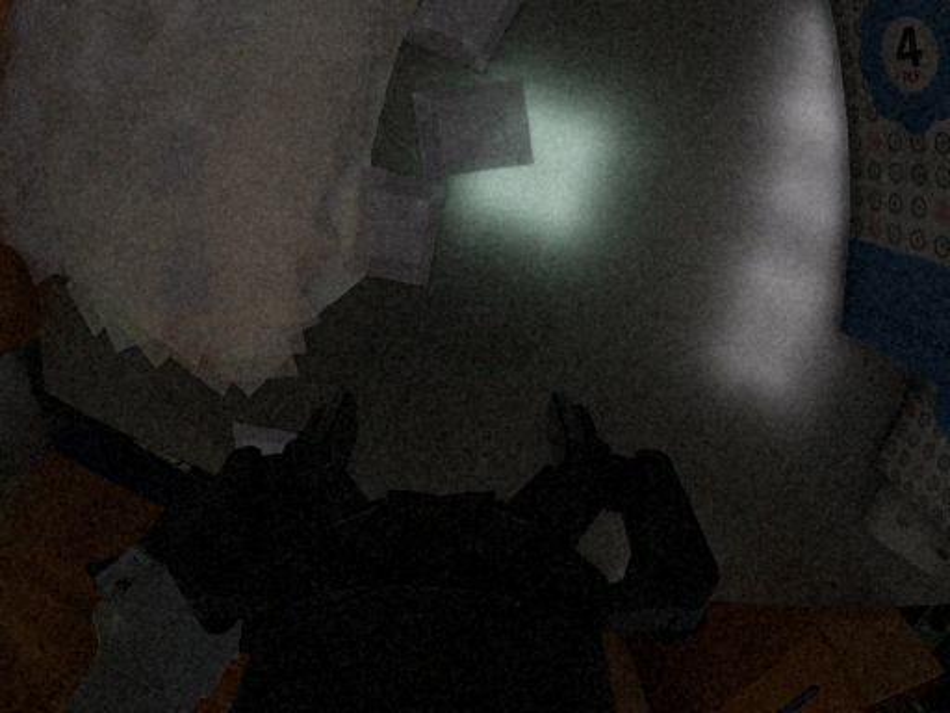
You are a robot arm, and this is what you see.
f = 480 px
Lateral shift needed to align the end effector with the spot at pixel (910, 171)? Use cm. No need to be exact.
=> right by 28
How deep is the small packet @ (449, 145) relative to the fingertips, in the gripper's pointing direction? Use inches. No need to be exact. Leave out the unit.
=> 5
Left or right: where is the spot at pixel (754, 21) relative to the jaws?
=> right
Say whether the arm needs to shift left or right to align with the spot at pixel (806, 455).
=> right
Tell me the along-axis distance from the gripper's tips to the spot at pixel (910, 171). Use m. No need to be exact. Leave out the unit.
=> 0.05
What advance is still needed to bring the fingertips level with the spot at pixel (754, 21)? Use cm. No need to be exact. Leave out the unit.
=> 13
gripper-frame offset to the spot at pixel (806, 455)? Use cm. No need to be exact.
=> right by 30, then down by 12, then forward by 11
